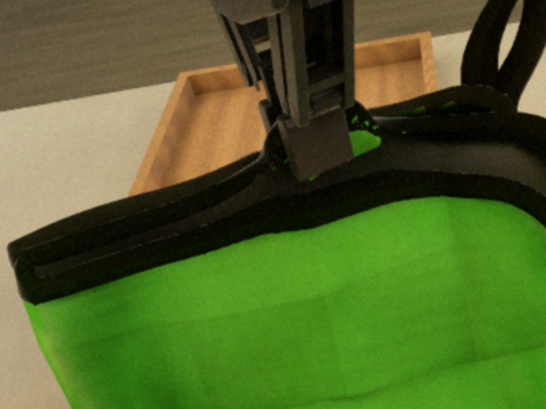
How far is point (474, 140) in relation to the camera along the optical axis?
0.868ft

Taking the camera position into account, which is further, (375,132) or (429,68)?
(429,68)

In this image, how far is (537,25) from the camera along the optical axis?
25.2 centimetres

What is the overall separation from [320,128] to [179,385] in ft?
0.395

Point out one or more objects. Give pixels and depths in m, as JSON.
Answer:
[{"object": "wooden tray wall", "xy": [164, 144], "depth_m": 0.521}]

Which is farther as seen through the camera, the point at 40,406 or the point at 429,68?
the point at 429,68

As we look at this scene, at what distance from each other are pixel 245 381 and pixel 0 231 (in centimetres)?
29.3

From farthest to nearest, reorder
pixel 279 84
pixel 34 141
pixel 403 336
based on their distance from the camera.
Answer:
pixel 34 141 → pixel 403 336 → pixel 279 84

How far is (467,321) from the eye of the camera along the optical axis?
28.8 centimetres

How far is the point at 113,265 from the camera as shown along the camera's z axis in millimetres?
265

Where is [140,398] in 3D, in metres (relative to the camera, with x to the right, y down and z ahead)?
(-0.049, 0.073, 0.292)

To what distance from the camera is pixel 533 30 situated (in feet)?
0.829

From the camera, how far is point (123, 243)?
26.4 cm

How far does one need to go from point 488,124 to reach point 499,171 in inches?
0.71

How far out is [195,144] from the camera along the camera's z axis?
0.538m

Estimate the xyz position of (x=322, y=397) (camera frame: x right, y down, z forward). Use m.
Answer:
(0.018, 0.073, 0.293)

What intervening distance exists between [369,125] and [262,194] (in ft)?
0.131

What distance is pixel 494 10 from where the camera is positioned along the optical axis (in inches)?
9.85
